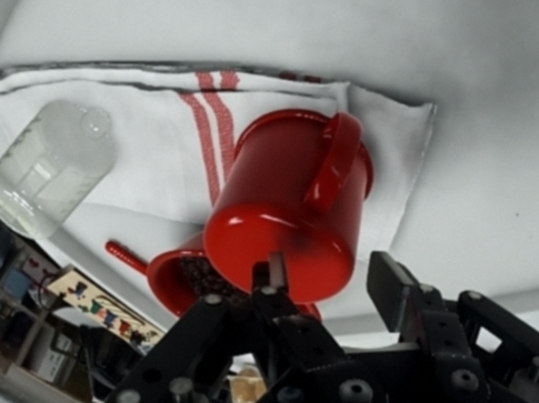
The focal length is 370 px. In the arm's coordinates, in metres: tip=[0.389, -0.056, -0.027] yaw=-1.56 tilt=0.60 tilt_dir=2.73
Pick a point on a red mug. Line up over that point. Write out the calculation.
Red mug: at (282, 188)
Where the gripper would land: (327, 261)
Error right in the picture ≈ -0.028 m
Error up in the picture ≈ 0.025 m
Picture right, in the arm's axes = (cos(yaw), sin(yaw)) = (cos(-1.56), sin(-1.56)) = (0.011, -1.000)
Picture up, in the arm's axes = (-sin(yaw), cos(yaw)) = (1.000, 0.011)
Move = error right × picture right + error up × picture up = -0.028 × (0.011, -1.000) + 0.025 × (1.000, 0.011) = (0.025, 0.028) m
New position = tip + move = (0.389, -0.056) + (0.025, 0.028) = (0.414, -0.028) m
Length of the move = √(0.025² + 0.028²) = 0.038 m
Lined up to begin with (within 0.02 m)? 0.038 ≥ 0.02, so no
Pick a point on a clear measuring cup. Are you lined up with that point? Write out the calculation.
Clear measuring cup: at (62, 180)
Where the gripper would land: (327, 261)
Error right in the picture ≈ -0.179 m
Error up in the picture ≈ -0.011 m, ignoring height (the point only appears above the landing spot because of the viewpoint)
Picture right, in the arm's axes = (cos(yaw), sin(yaw)) = (cos(-1.56), sin(-1.56)) = (0.011, -1.000)
Picture up, in the arm's axes = (-sin(yaw), cos(yaw)) = (1.000, 0.011)
Move = error right × picture right + error up × picture up = -0.179 × (0.011, -1.000) + (-0.011) × (1.000, 0.011) = (-0.013, 0.179) m
New position = tip + move = (0.389, -0.056) + (-0.013, 0.179) = (0.376, 0.123) m
Length of the move = √((-0.013)² + 0.179²) = 0.179 m
Lined up (within 0.02 m)? 0.179 ≥ 0.02, so no
